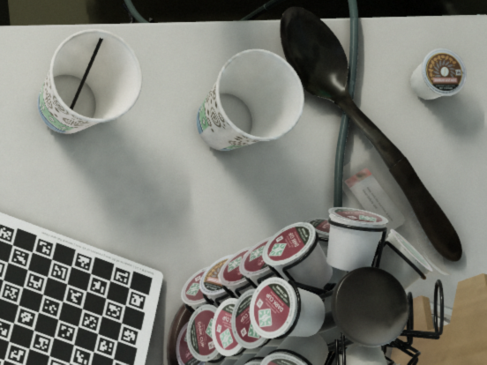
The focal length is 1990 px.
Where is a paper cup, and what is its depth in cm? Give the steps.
Position in the image: (269, 90)
Opposite edges: (214, 84), (292, 128)
Apparent size = sqrt((292 - 214)^2 + (128 - 84)^2) = 90 px
Actual size ≈ 8.6 cm
Depth = focal length * actual size / apparent size = 1990 * 8.6 / 90 = 190.2 cm
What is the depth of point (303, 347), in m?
1.630
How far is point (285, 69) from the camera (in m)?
1.897
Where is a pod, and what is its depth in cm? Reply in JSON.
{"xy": [296, 240], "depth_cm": 165.3}
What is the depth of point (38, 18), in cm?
288.6
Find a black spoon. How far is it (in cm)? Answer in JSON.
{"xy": [314, 53], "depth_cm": 202.4}
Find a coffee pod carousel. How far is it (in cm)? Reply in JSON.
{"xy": [361, 313], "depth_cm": 160.6}
